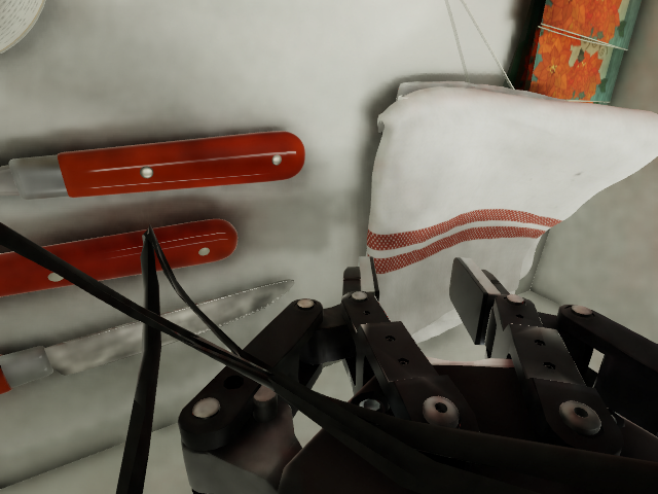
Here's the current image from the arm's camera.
What's the camera's distance to the red handled knife at <80, 356>? Reply in plain English.

Roughly 148 mm from the viewpoint.

Does the camera see pixel <570, 98> from a shorter distance than pixel <172, 446>? Reply YES or NO.

NO.

How far is pixel <434, 410> from me, looking through this camera? Reply in plain English.

It's 67 mm away.

What's the depth of pixel <482, 285> in this frame? Reply in plain English.

Looks like 135 mm.

Looking at this photo, what's the depth of pixel <351, 90>? Reply in plain English.

I'd say 173 mm.

